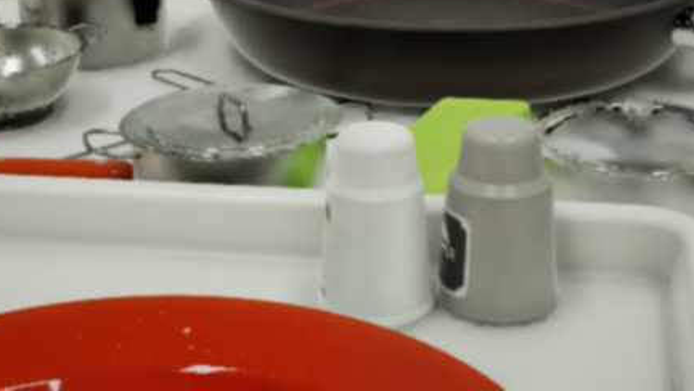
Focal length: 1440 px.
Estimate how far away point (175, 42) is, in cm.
91.4
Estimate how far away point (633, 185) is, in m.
0.613
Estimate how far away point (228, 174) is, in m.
0.615
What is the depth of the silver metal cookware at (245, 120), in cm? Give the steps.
Actual span ≈ 9.8 cm
Opposite edges: (125, 120), (340, 120)
Apparent span = 340 - 125 = 215 px
Depth = focal length * actual span / apparent span = 1440 * 9.8 / 215 = 65.6 cm
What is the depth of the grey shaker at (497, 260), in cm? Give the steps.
Actual span ≈ 5.6 cm
Opposite edges: (496, 324), (499, 175)
Apparent span = sqrt((499 - 496)^2 + (324 - 175)^2) = 149 px
Depth = focal length * actual span / apparent span = 1440 * 5.6 / 149 = 54.1 cm
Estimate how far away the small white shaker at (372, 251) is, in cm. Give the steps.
Actual span ≈ 3.9 cm
Opposite edges: (323, 252), (427, 250)
Apparent span = sqrt((427 - 323)^2 + (252 - 250)^2) = 104 px
Depth = focal length * actual span / apparent span = 1440 * 3.9 / 104 = 54.0 cm
